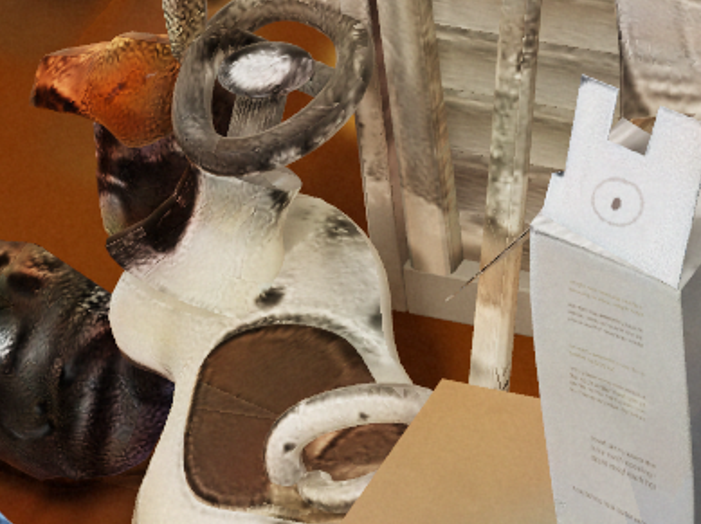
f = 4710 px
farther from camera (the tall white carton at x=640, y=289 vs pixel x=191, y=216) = pixel x=191, y=216
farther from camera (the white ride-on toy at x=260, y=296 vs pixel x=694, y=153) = the white ride-on toy at x=260, y=296
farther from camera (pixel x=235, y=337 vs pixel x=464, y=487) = pixel x=235, y=337
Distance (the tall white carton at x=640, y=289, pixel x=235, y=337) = 1.1 m
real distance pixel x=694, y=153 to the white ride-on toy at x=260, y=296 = 1.2 m
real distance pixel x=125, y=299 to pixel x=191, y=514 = 0.3 m
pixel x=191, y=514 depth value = 3.5 m
